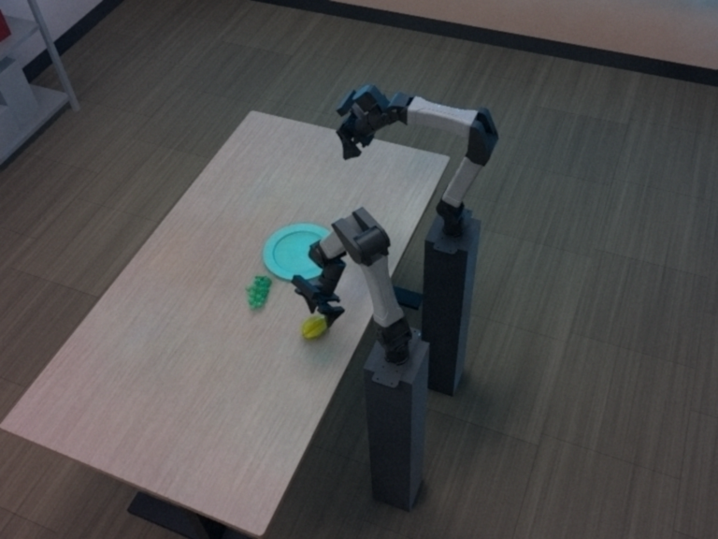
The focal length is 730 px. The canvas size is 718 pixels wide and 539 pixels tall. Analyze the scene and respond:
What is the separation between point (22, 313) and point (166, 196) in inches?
34.91

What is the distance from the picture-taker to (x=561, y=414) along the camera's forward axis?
280.5 centimetres

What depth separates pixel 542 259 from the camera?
10.866ft

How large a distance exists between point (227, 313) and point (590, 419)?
146.3 centimetres

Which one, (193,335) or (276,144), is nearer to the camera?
(193,335)

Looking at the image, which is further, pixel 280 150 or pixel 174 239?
pixel 280 150

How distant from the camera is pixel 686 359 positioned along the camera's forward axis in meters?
2.937

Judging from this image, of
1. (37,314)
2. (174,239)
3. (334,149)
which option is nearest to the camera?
(174,239)

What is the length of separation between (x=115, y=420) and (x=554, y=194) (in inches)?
94.23

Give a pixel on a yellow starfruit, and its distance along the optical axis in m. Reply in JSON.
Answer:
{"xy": [308, 327], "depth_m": 2.135}

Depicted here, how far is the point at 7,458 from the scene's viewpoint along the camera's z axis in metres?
2.786

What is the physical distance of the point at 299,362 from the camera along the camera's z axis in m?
2.121

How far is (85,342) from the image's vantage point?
7.228ft

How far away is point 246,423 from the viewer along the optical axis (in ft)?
6.564

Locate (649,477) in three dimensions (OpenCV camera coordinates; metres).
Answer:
(1.046, 0.749, 2.626)

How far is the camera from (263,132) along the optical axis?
9.223 feet

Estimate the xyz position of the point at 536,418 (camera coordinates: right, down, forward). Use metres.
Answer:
(0.680, 0.572, 2.797)

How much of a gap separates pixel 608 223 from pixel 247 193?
5.862 feet
